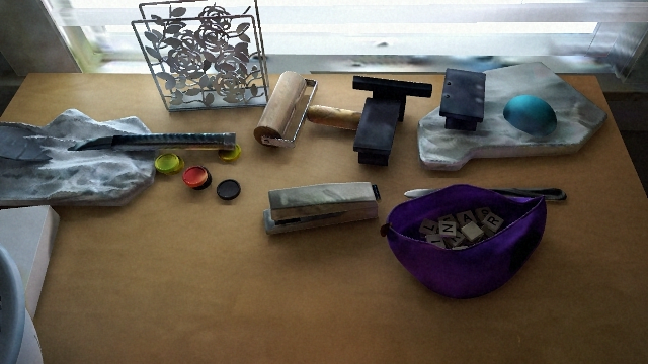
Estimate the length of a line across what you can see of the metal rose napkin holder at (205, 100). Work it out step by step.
True span ≈ 16.1 cm
Edges: (144, 58), (264, 50)
Span in pixels = √((264 − 144)² + (58 − 50)²) = 120 px
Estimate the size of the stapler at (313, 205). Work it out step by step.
True span ≈ 14.3 cm
Edges: (263, 213), (379, 195)
Span in pixels = √((379 − 263)² + (213 − 195)²) = 117 px
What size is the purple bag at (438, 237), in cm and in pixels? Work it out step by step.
True span ≈ 17.2 cm
Edges: (380, 229), (532, 252)
Span in pixels = √((532 − 380)² + (252 − 229)²) = 154 px
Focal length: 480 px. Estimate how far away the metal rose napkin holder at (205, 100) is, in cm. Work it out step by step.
Depth = focal length × true span ÷ span in pixels = 480 × 16.1 ÷ 120 = 64.4 cm
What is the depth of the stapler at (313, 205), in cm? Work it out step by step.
Depth = focal length × true span ÷ span in pixels = 480 × 14.3 ÷ 117 = 58.7 cm
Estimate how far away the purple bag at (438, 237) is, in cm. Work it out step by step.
Depth = focal length × true span ÷ span in pixels = 480 × 17.2 ÷ 154 = 53.6 cm
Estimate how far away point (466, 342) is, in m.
0.492
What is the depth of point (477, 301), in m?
0.517
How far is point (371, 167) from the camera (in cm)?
63.4
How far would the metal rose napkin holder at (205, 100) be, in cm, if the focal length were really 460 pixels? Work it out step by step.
Depth = focal length × true span ÷ span in pixels = 460 × 16.1 ÷ 120 = 61.7 cm
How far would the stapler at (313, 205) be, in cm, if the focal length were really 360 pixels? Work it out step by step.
Depth = focal length × true span ÷ span in pixels = 360 × 14.3 ÷ 117 = 44.0 cm
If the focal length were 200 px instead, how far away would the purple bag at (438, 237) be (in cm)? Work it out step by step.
Depth = focal length × true span ÷ span in pixels = 200 × 17.2 ÷ 154 = 22.3 cm
